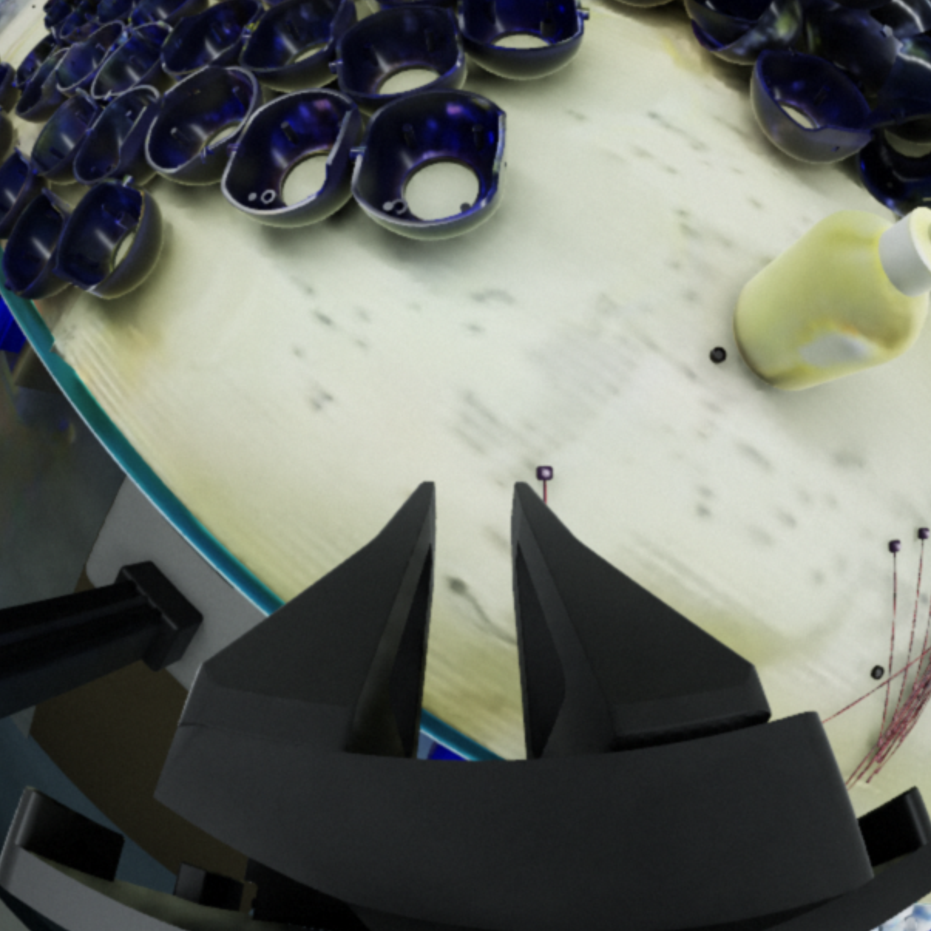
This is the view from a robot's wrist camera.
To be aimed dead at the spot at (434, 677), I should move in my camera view down.
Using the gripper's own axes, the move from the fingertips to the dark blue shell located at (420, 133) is 23 mm left, 84 mm up and 135 mm forward.
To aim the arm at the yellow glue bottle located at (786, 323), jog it 101 mm right and 34 mm up.
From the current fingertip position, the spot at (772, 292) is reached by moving 100 mm right, 41 mm up and 51 mm forward.
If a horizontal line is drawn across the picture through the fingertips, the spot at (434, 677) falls below it.
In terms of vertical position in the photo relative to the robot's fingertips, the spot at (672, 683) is further down.
